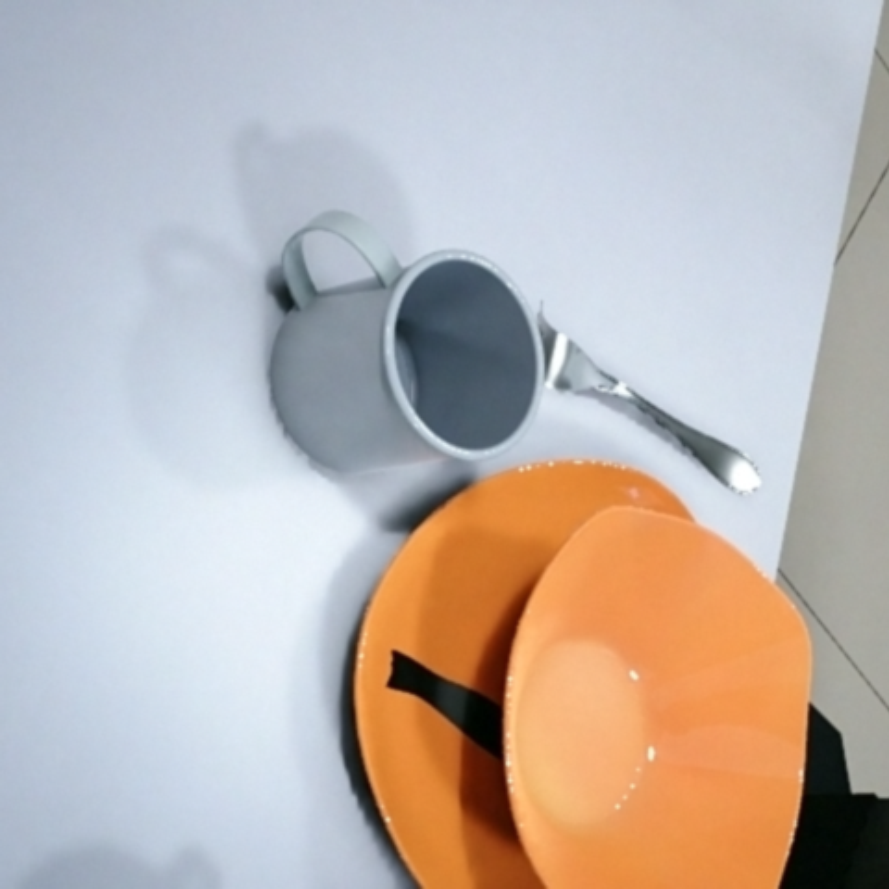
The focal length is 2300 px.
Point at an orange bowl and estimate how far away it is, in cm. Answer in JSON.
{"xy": [632, 797], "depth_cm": 109.2}
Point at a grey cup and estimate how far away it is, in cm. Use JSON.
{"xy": [380, 356], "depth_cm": 92.6}
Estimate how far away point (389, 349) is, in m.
0.920
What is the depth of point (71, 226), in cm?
91.5
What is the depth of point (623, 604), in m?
1.079
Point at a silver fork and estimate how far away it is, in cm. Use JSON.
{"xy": [567, 356], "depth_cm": 111.0}
